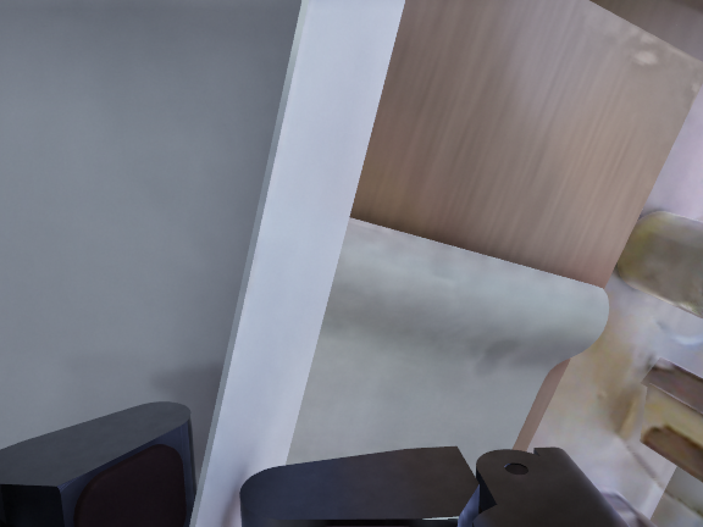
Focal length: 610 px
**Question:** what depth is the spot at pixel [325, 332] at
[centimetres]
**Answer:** 47.6 cm.

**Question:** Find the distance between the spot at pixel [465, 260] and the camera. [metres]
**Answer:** 0.464 m.

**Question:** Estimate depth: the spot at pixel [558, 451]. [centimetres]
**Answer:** 14.5 cm.

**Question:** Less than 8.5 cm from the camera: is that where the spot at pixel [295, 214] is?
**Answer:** No.

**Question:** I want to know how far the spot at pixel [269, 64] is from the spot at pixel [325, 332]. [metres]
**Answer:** 0.298 m.

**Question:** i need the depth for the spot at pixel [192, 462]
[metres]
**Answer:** 0.168 m.

